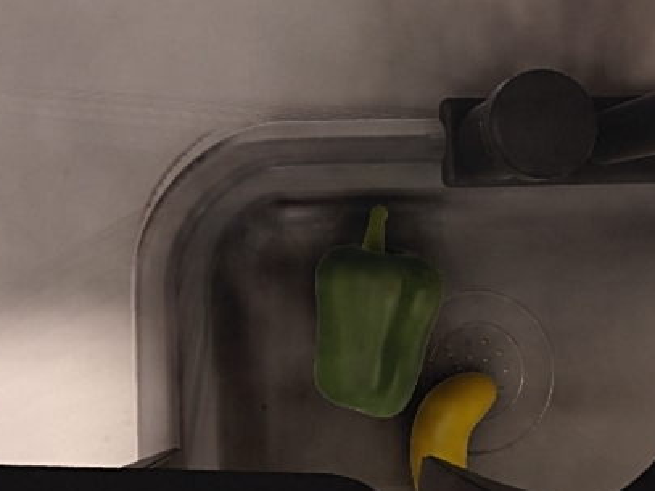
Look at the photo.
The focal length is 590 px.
From the viewpoint of this photo, the yellow banana seen at x=443, y=429 is 225 mm away.
The vector from the green bell pepper seen at x=354, y=366 to the yellow banana seen at x=443, y=429 has a length of 49 mm.
Comparing how far the surface at x=153, y=417 and the green bell pepper seen at x=354, y=366 are from the camera, the nearer is the surface at x=153, y=417.
The surface at x=583, y=33 has a depth from the camera of 188 mm.
